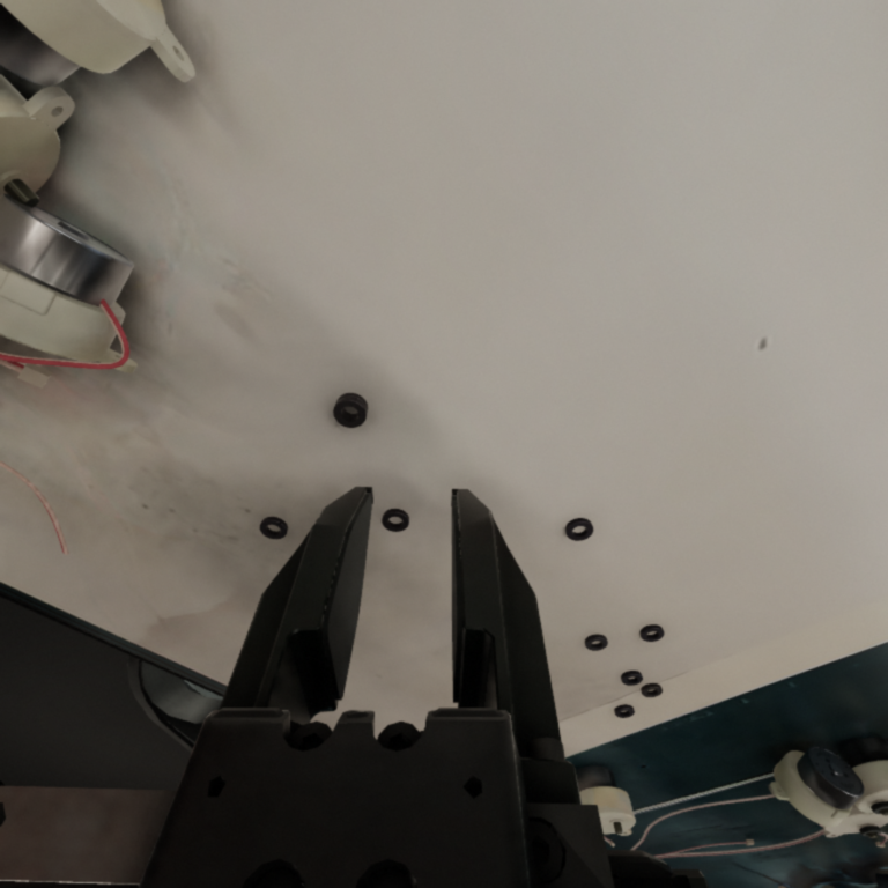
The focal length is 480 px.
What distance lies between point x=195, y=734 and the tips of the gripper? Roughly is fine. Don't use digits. thirty-one centimetres
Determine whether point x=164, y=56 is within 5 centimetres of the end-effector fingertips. nope
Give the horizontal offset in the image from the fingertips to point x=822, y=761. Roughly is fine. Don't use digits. right: twenty centimetres
